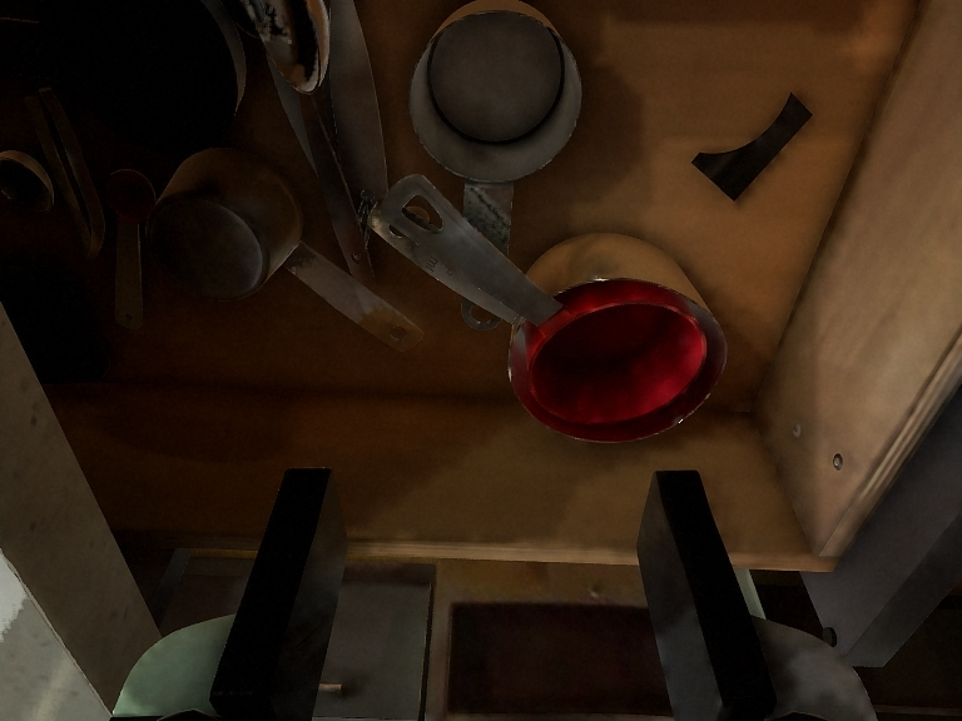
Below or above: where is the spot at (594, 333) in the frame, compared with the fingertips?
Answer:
In the frame, the spot at (594, 333) is above the fingertips.
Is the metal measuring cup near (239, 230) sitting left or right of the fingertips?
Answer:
Going by the photo, left.
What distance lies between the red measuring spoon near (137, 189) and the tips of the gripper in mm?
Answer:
Close to 229 mm.
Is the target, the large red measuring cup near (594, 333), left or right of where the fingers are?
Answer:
I'm going with right.
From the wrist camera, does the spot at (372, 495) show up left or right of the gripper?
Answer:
Looks like left.
